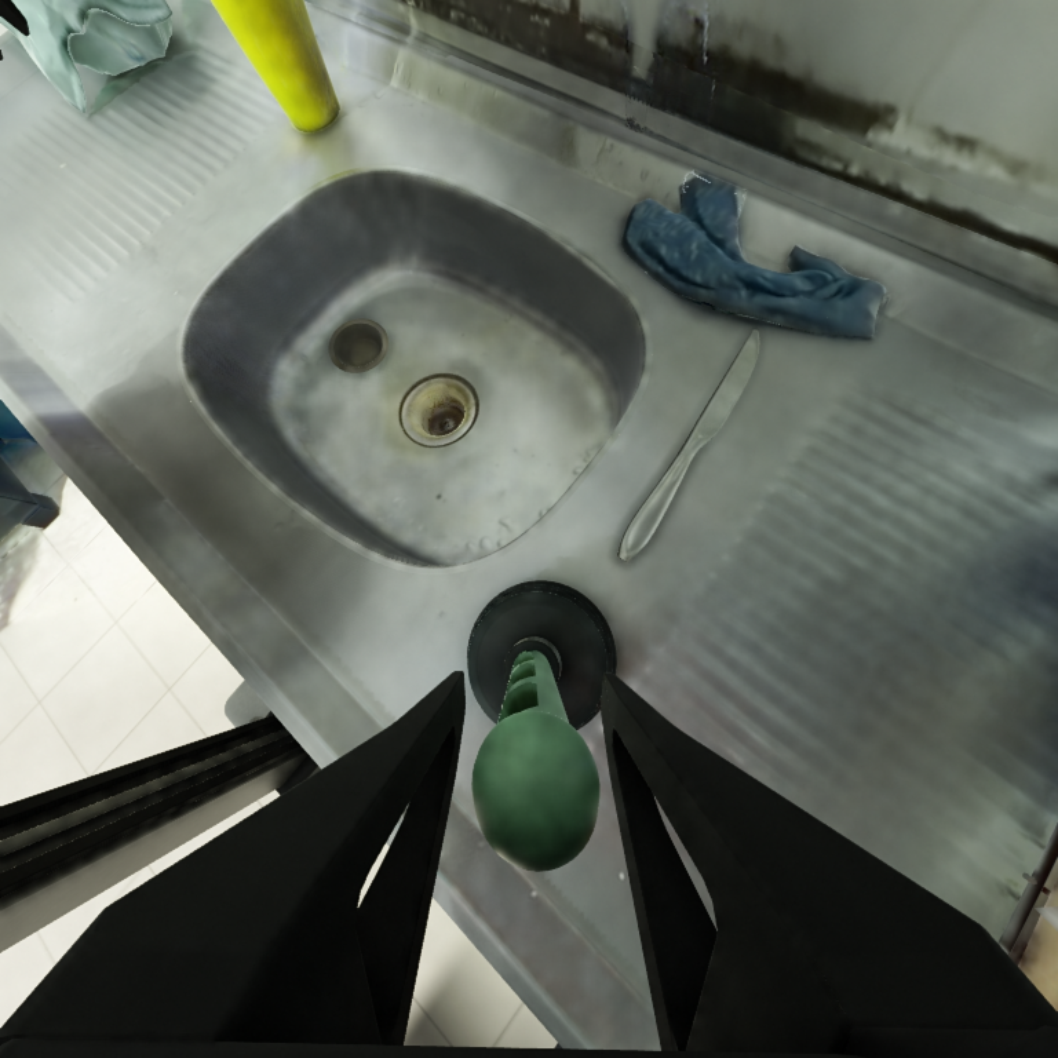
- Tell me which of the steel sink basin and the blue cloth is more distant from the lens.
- The steel sink basin is deeper.
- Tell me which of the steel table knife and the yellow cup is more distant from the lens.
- The yellow cup is deeper.
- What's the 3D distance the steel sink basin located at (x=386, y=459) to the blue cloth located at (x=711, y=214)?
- Approximately 36.0 cm.
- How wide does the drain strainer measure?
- Something like 6.9 cm.
